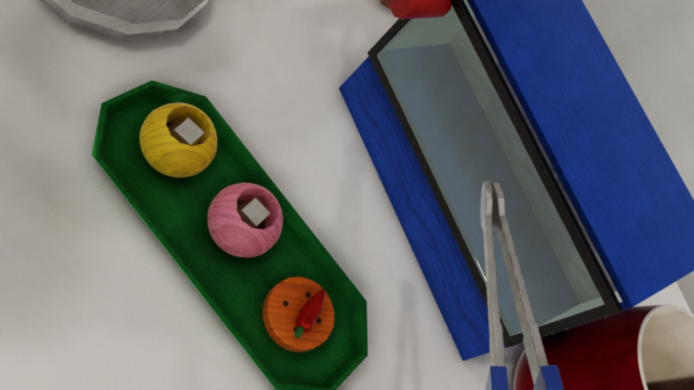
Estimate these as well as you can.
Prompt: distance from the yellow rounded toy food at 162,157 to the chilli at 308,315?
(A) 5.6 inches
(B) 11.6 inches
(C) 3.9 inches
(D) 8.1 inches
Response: (C)

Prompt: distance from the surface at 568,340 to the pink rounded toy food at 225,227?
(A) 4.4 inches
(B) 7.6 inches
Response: (B)

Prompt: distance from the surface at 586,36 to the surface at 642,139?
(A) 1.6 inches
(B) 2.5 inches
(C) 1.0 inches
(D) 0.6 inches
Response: (B)

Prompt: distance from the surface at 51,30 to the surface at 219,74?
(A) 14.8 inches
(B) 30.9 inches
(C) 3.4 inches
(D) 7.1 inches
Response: (C)

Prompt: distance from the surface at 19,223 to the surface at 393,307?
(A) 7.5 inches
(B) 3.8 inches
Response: (A)

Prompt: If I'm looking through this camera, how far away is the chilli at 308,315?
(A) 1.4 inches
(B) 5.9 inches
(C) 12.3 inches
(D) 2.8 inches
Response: (C)

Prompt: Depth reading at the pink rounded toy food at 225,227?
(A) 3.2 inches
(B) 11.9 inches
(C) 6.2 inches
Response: (B)

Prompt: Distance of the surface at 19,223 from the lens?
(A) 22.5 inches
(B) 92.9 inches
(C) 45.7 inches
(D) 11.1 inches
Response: (D)

